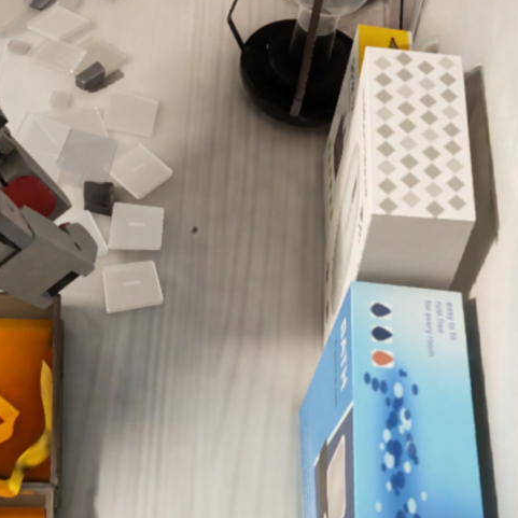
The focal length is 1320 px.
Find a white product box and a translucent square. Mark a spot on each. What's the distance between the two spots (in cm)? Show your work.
White product box: at (419, 186), depth ≈ 67.3 cm
Translucent square: at (102, 150), depth ≈ 88.6 cm
Offset in the image plane ≈ 19.8 cm
Depth offset = 88.6 - 67.3 = 21.3 cm
Straight-line distance = √(offset in the image plane² + depth offset²) = √(19.8² + 21.3²) = 29.1 cm
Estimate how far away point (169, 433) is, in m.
0.787
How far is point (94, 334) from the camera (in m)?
0.819
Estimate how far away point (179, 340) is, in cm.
82.6
